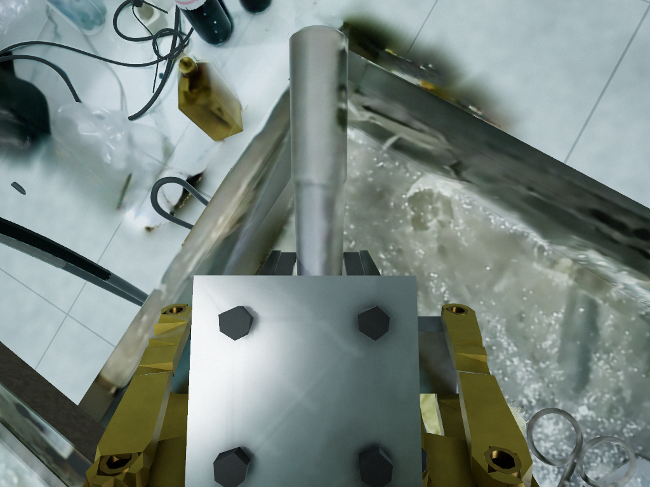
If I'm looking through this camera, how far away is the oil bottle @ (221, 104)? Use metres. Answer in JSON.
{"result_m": 0.804}

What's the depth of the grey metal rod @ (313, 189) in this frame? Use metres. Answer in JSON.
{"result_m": 0.183}

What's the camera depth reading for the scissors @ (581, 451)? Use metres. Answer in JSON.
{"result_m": 0.236}

